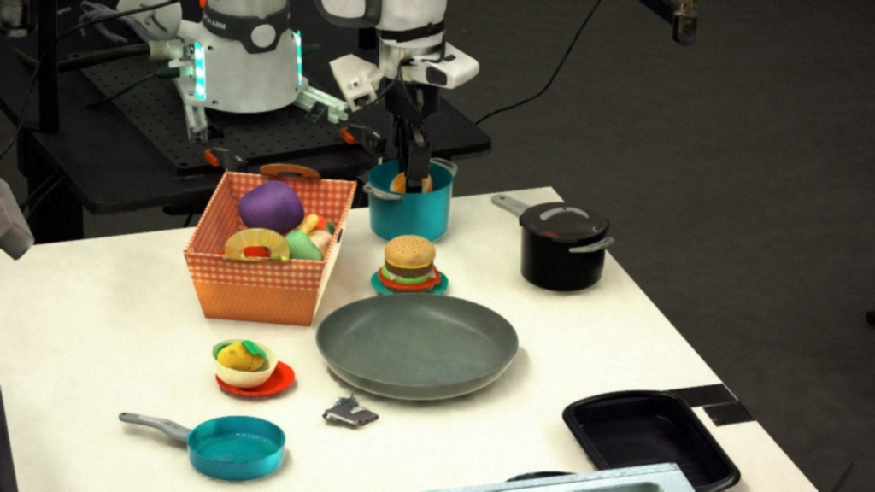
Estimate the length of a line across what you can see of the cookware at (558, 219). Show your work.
Real size ≈ 11.2 cm
Edge pixels: (521, 216), (607, 224)
Size in the image = sqrt((607 - 521)^2 + (224 - 216)^2) = 86 px
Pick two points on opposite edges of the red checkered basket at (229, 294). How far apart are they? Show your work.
Real size ≈ 18.1 cm
Edge pixels: (196, 226), (333, 263)
Size in the image = sqrt((333 - 196)^2 + (263 - 226)^2) = 142 px
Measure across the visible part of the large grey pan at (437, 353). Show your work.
Real size ≈ 24.7 cm
Edge pixels: (317, 346), (517, 346)
Size in the image = 517 - 317 = 200 px
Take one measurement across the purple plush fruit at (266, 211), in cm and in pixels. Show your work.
Real size ≈ 7.7 cm
Edge pixels: (244, 223), (298, 196)
Size in the image = sqrt((298 - 244)^2 + (223 - 196)^2) = 60 px
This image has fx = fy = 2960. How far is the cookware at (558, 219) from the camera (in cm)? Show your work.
Distance from the camera = focal length * real size / size in the image = 2960 * 11.2 / 86 = 385.5 cm
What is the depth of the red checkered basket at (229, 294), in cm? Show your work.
Distance from the camera = focal length * real size / size in the image = 2960 * 18.1 / 142 = 377.3 cm
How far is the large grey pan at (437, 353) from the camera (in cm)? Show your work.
Distance from the camera = focal length * real size / size in the image = 2960 * 24.7 / 200 = 365.6 cm
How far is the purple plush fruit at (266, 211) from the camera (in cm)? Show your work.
Distance from the camera = focal length * real size / size in the image = 2960 * 7.7 / 60 = 379.9 cm
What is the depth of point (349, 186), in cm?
389.5
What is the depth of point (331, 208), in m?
3.90
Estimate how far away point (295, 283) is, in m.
3.69
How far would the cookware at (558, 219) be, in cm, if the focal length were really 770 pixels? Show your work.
Distance from the camera = focal length * real size / size in the image = 770 * 11.2 / 86 = 100.3 cm
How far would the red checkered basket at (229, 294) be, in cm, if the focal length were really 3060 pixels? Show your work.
Distance from the camera = focal length * real size / size in the image = 3060 * 18.1 / 142 = 390.0 cm
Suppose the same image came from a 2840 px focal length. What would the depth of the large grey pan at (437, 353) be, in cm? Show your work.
Distance from the camera = focal length * real size / size in the image = 2840 * 24.7 / 200 = 350.7 cm
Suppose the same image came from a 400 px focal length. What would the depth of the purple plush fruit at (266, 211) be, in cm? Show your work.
Distance from the camera = focal length * real size / size in the image = 400 * 7.7 / 60 = 51.3 cm
